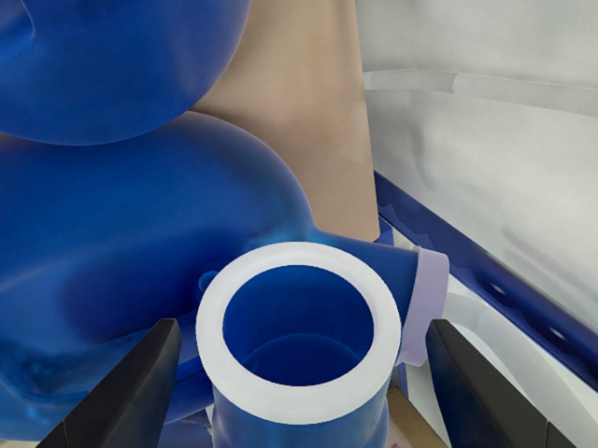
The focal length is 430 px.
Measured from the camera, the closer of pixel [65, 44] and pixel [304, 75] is pixel [65, 44].
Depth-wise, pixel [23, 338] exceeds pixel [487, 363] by 64 mm.
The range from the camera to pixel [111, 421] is 84 mm.
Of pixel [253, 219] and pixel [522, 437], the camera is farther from pixel [253, 219].
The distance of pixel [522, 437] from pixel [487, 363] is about 20 mm.
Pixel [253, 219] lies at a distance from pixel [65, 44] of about 108 mm.
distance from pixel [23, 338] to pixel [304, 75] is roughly 203 mm
